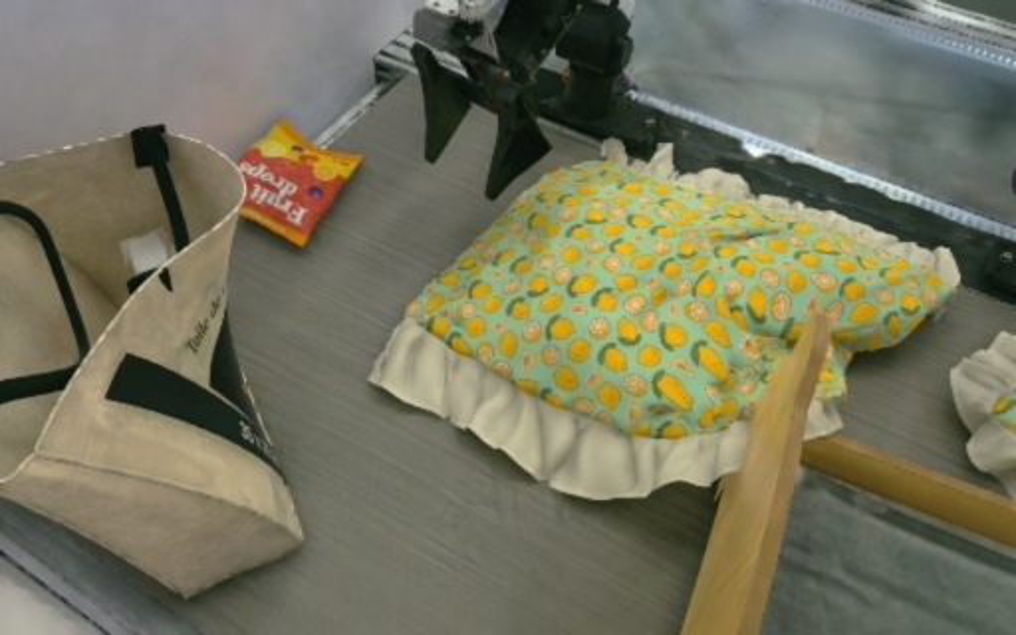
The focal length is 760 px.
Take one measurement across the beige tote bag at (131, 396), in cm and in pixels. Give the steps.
Physical size ≈ 36.2 cm
Edge pixels: (89, 141), (163, 583)
Size in pixels = √((163 - 89)² + (583 - 141)²) = 448 px
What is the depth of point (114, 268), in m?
0.76
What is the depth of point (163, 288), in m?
0.54
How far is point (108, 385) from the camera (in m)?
0.50
